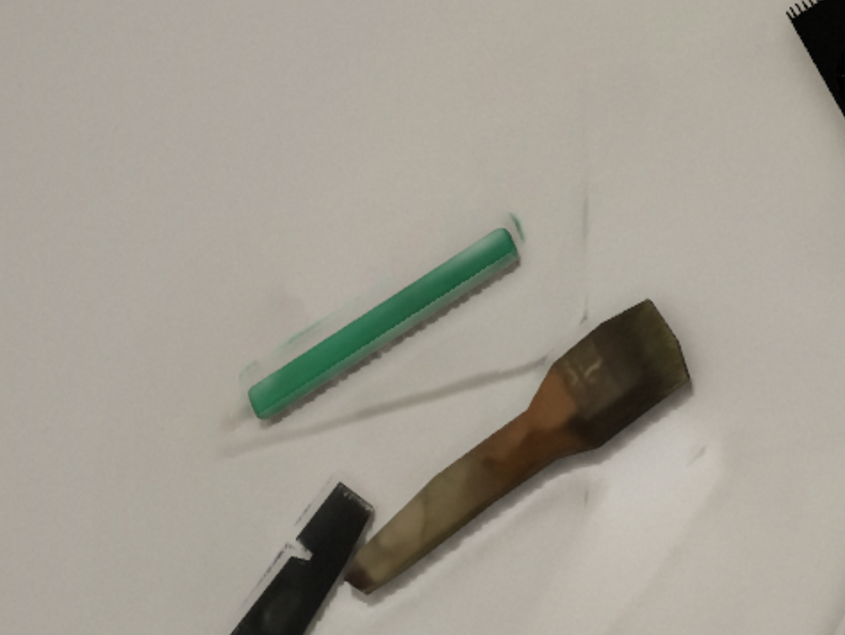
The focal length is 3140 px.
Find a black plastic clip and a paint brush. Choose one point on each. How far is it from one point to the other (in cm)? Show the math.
Black plastic clip: pixel (277, 634), depth ≈ 125.7 cm
Paint brush: pixel (623, 359), depth ≈ 123.6 cm
Gap in the image plane ≈ 17.7 cm
Depth gap = 125.7 − 123.6 = 2.1 cm
Total distance = √(gap in the image plane² + depth gap²) = √(17.7² + 2.1²) = 17.8 cm
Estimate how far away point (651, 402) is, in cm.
122.4
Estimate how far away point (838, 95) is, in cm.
124.4
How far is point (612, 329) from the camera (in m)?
1.247
